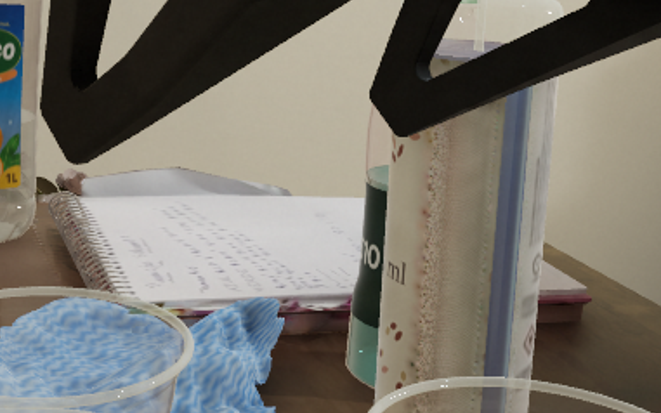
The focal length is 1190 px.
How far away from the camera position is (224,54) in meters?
0.17

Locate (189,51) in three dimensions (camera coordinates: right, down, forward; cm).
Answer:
(-2.0, -2.3, 17.2)

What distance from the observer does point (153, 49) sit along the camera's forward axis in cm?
18.2

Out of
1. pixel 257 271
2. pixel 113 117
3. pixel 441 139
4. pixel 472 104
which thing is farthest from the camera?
pixel 257 271

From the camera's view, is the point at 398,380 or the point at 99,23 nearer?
the point at 99,23

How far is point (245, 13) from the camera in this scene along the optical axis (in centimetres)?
15.8

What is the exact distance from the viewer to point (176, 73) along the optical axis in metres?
0.18

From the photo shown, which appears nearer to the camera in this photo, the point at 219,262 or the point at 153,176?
the point at 219,262

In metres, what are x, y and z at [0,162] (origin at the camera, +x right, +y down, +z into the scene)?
(-0.204, -0.027, 0.726)

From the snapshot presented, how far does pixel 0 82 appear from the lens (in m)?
0.71

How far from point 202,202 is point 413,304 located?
0.47 metres

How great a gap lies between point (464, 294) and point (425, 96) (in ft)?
0.27

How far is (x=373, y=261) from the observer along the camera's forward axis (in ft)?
1.84

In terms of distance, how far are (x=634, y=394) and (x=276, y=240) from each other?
233 millimetres

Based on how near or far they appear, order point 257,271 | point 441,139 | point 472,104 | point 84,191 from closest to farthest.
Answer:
point 472,104 → point 441,139 → point 257,271 → point 84,191

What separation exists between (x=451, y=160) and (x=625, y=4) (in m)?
0.09

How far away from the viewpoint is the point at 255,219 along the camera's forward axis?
77.1cm

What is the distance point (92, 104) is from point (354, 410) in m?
0.37

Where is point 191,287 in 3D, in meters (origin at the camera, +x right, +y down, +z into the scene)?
(-0.074, 0.043, 0.632)

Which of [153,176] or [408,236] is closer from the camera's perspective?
[408,236]

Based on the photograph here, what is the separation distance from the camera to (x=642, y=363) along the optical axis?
650mm

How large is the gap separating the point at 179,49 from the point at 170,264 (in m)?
0.49

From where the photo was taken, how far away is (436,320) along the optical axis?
345 mm
